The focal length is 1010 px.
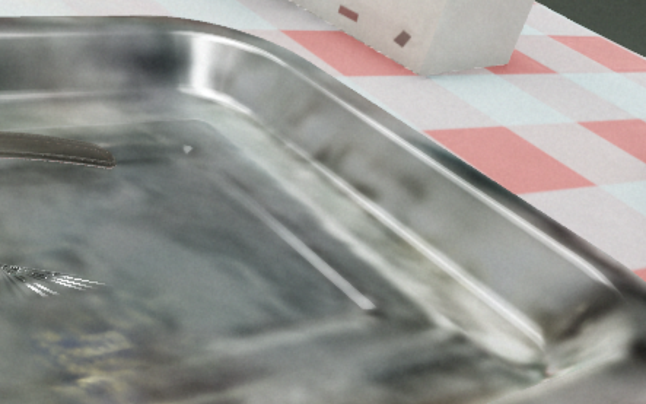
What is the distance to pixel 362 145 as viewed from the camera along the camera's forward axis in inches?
10.63

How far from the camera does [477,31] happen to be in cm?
38.7

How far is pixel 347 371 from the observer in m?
0.193

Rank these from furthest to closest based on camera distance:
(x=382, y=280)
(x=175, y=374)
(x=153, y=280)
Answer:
(x=382, y=280) > (x=153, y=280) > (x=175, y=374)

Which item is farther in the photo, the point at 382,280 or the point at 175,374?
the point at 382,280

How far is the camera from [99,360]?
0.173 meters

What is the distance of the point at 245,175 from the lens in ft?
0.831

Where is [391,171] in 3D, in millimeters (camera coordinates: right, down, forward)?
(17, -8, 263)

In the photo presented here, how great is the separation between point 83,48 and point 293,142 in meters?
0.063

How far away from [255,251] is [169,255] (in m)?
0.022

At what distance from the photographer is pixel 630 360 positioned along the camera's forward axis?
7.89 inches

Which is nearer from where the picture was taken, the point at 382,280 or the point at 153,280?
the point at 153,280

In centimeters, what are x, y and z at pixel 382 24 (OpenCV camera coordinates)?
(2.2, -6.6, 38.2)

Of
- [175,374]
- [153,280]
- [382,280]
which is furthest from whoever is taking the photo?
[382,280]

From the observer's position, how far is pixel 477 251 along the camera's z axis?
24.4 centimetres

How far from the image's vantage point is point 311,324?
205mm

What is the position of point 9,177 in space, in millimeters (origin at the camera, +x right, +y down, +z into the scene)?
(-70, -6, 219)

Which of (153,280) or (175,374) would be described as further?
(153,280)

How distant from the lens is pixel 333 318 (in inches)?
8.25

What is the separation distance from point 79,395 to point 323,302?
0.066 metres

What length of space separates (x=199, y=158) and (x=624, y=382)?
11.5 cm

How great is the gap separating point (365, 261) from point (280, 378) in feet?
0.180

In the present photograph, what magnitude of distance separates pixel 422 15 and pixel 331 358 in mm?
203
